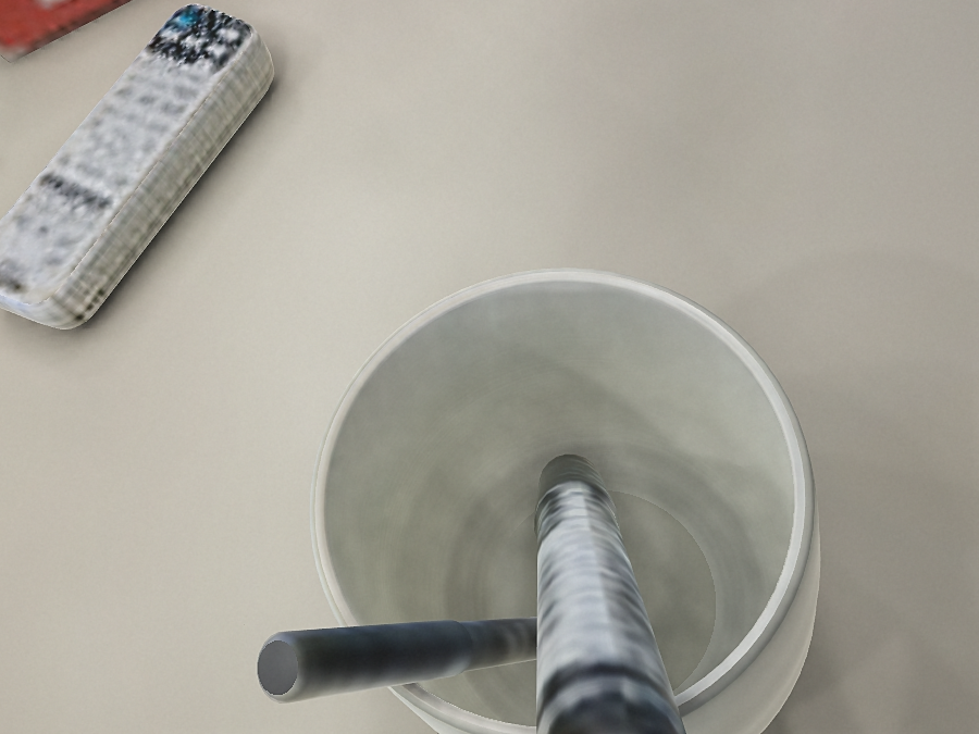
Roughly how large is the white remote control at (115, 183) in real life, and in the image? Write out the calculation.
Real size: about 13.9 cm
Edges: (9, 311), (249, 23)
Size in the image = sqrt((249 - 9)^2 + (311 - 23)^2) = 375 px
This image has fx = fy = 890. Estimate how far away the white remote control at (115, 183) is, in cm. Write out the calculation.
Depth = focal length * real size / size in the image = 890 * 13.9 / 375 = 33.0 cm
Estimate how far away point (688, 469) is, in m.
0.230
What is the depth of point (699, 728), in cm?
13.4
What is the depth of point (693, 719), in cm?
12.9
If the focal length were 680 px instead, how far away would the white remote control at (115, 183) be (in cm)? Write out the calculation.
Depth = focal length * real size / size in the image = 680 * 13.9 / 375 = 25.2 cm
